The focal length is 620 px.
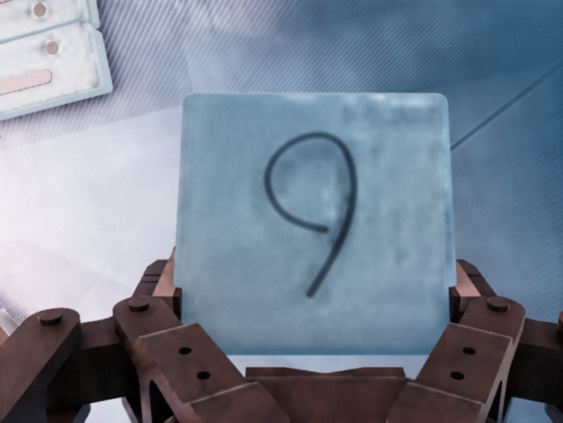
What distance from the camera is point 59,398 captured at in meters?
0.135

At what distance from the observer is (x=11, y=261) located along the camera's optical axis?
292 mm

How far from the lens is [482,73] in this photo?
0.842 ft

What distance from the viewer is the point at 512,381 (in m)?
0.139

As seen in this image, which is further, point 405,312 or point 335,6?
point 335,6

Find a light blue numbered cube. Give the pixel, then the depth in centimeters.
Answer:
(369, 254), 15.4 centimeters

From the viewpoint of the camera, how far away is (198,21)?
0.904 ft

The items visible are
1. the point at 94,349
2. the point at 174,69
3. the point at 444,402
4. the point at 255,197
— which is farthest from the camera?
the point at 174,69

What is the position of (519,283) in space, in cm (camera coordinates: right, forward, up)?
(9.9, 25.6, -3.0)

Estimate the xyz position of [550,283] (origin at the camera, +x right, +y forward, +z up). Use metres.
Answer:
(0.111, 0.254, -0.029)

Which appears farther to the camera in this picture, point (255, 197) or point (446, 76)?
point (446, 76)

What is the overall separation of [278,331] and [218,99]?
0.198ft

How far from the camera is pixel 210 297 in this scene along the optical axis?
15.2cm

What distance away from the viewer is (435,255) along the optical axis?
0.154m

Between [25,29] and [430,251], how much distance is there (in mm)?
210

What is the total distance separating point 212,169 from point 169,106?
132mm

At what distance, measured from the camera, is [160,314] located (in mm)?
138

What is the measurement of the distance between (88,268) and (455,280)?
18.7cm
